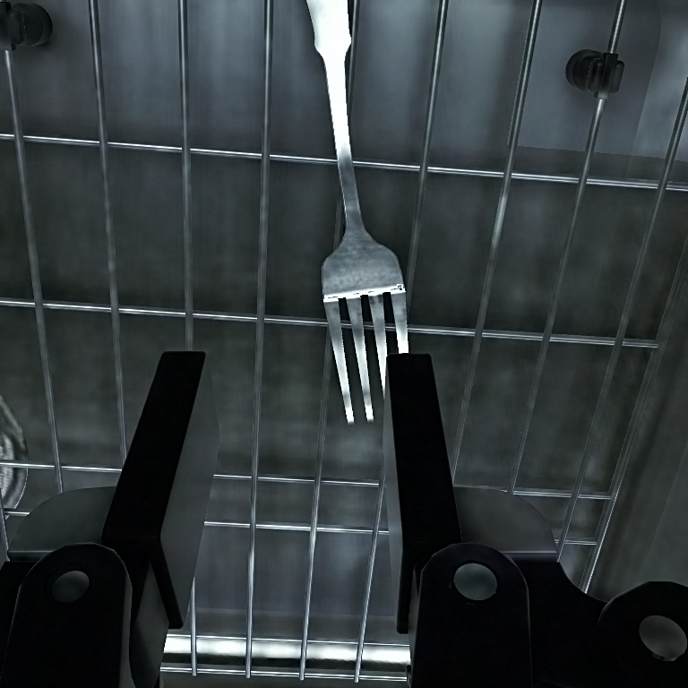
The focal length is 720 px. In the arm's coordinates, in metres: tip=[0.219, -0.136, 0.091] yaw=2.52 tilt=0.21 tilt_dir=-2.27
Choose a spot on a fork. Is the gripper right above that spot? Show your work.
Fork: pixel (330, 31)
Going straight down, the gripper lands at: (316, 171)
Gap right in the picture: about 0.005 m
Gap up in the picture: about 0.049 m
Picture right, in the arm's axes = (cos(yaw), sin(yaw)) = (cos(2.52), sin(2.52)) = (-0.813, 0.582)
Picture up, in the arm's axes = (-sin(yaw), cos(yaw)) = (-0.582, -0.813)
Move = gap right * picture right + gap up * picture up = 0.005 * (-0.813, 0.582) + 0.049 * (-0.582, -0.813) = (-0.033, -0.037) m
New position = tip + move = (0.219, -0.136) + (-0.033, -0.037) = (0.186, -0.173) m
Distance to move = sqrt((-0.033)^2 + (-0.037)^2) = 0.050 m
Lined up (within 0.02 m)? 0.050 >= 0.02, so no
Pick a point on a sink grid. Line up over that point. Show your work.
Sink grid: pixel (26, 19)
Going straight down, the gripper lands at: (316, 171)
Gap right in the picture: about -0.090 m
Gap up in the picture: about 0.052 m
Picture right, in the arm's axes = (cos(yaw), sin(yaw)) = (cos(2.52), sin(2.52)) = (-0.813, 0.582)
Picture up, in the arm's axes = (-sin(yaw), cos(yaw)) = (-0.582, -0.813)
Move = gap right * picture right + gap up * picture up = -0.090 * (-0.813, 0.582) + 0.052 * (-0.582, -0.813) = (0.043, -0.095) m
New position = tip + move = (0.219, -0.136) + (0.043, -0.095) = (0.262, -0.231) m
Distance to move = sqrt(0.043^2 + (-0.095)^2) = 0.104 m
Lined up already (within 0.02 m)? 0.104 >= 0.02, so no
